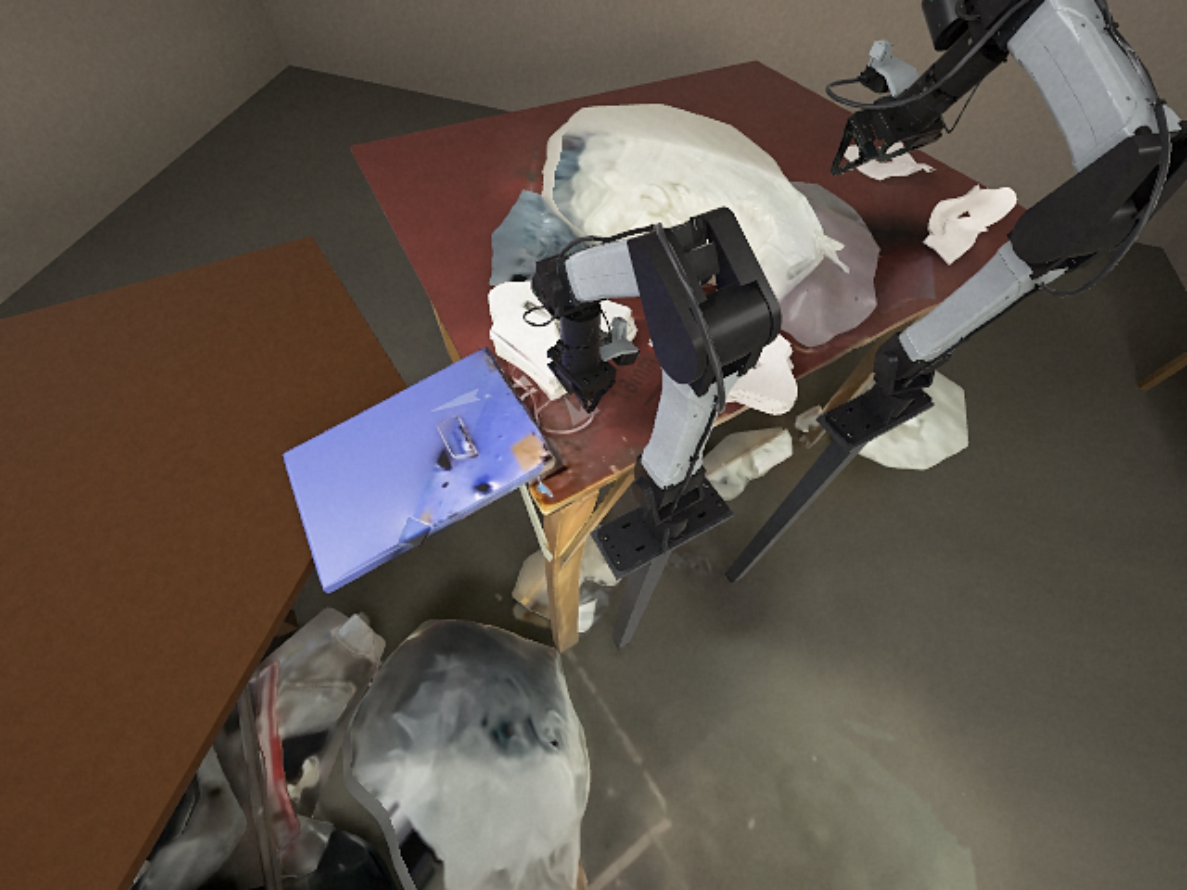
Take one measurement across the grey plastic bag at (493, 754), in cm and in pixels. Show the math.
True size ≈ 58.5 cm
Opposite edges: (343, 754), (587, 754)
Size in pixels = 587 − 343 = 244 px
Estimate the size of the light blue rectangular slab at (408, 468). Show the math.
True size ≈ 38.0 cm
Opposite edges: (304, 524), (526, 407)
Size in pixels = √((526 − 304)² + (524 − 407)²) = 251 px
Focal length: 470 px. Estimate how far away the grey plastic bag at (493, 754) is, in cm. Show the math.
Distance from the camera = focal length × true size ÷ size in pixels = 470 × 58.5 ÷ 244 = 112.7 cm
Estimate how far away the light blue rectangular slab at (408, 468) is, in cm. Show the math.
Distance from the camera = focal length × true size ÷ size in pixels = 470 × 38.0 ÷ 251 = 71.2 cm
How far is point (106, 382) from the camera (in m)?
0.851
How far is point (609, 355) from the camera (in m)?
0.714
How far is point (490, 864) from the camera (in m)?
1.055
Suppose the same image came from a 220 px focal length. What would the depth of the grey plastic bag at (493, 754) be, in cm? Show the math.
Distance from the camera = focal length × true size ÷ size in pixels = 220 × 58.5 ÷ 244 = 52.7 cm
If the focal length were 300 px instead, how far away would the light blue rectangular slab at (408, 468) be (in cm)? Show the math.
Distance from the camera = focal length × true size ÷ size in pixels = 300 × 38.0 ÷ 251 = 45.4 cm
